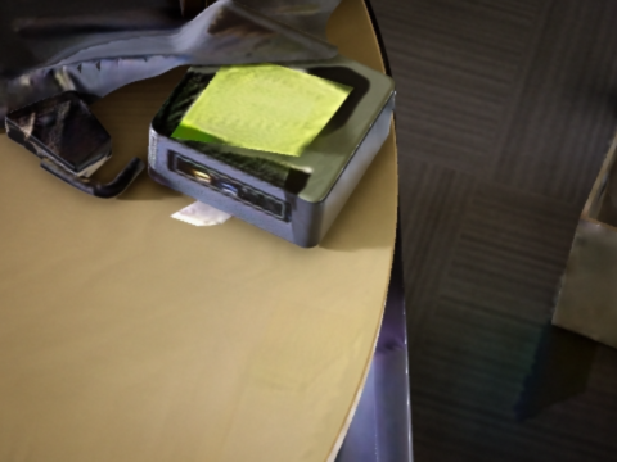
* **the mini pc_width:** 0.12 m
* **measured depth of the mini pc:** 1.46 m
